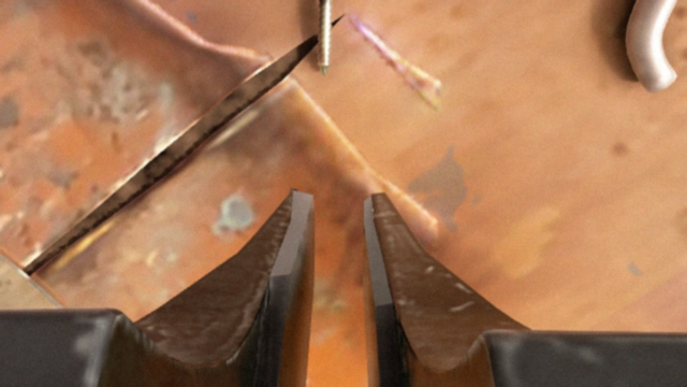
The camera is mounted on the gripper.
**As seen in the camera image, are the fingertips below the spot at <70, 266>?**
nope

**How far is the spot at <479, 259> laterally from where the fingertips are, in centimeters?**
right 4.5 cm

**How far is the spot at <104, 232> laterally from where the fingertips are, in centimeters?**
left 7.4 cm

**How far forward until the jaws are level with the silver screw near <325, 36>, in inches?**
about 2.6 in

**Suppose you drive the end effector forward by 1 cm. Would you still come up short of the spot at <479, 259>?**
yep

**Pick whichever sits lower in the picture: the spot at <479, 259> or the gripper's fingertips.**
the spot at <479, 259>

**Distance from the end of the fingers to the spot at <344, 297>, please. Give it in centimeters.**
about 9.8 cm

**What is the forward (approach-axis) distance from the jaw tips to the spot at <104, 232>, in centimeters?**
about 3.4 cm

